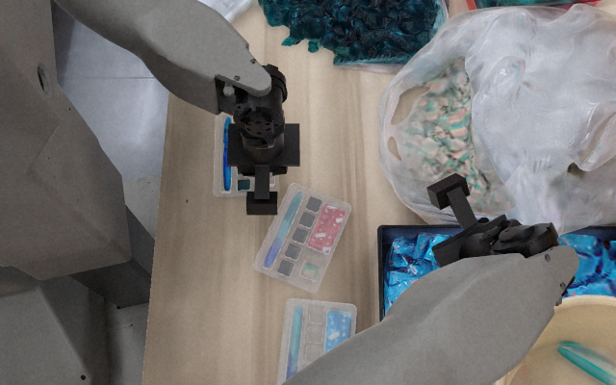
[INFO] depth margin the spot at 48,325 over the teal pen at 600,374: 0.426 m.
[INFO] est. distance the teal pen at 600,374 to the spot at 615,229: 0.221 m.
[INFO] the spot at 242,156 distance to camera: 0.821 m.
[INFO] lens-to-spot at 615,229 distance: 0.825 m.
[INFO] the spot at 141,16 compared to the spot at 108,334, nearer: The spot at 141,16.
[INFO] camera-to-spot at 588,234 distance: 0.845 m.
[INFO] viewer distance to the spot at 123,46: 0.740 m.
